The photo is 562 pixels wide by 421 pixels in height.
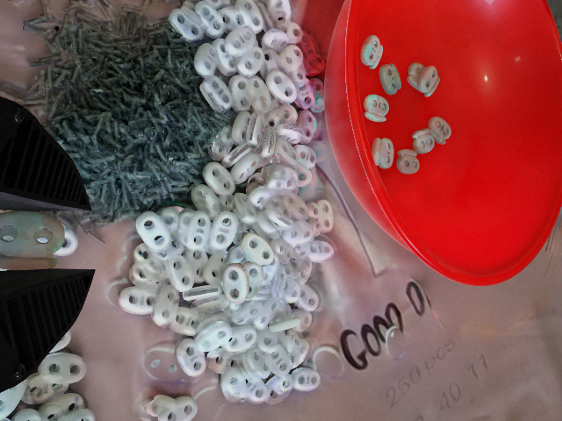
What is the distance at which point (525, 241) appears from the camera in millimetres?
426

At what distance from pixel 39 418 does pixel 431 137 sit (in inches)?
13.41

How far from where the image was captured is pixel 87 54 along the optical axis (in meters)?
0.30

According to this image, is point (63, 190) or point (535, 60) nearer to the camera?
point (63, 190)

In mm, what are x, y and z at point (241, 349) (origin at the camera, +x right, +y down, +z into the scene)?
(-23, 83, 337)

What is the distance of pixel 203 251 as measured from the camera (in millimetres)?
329

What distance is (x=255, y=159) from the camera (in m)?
0.34

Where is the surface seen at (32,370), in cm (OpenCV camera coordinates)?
(-6.4, 4.1, 14.6)

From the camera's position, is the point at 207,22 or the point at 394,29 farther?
the point at 394,29

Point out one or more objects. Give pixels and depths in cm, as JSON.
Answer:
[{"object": "white oval disc", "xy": [228, 292], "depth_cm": 32.0}]

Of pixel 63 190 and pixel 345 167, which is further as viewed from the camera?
pixel 345 167

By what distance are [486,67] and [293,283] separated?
0.27 metres

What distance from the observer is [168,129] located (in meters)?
0.30

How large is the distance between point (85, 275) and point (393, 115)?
316mm

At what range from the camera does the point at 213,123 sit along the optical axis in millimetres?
335

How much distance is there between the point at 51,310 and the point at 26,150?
45 millimetres

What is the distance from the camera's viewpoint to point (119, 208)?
0.30 meters

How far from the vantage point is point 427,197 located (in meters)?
0.45
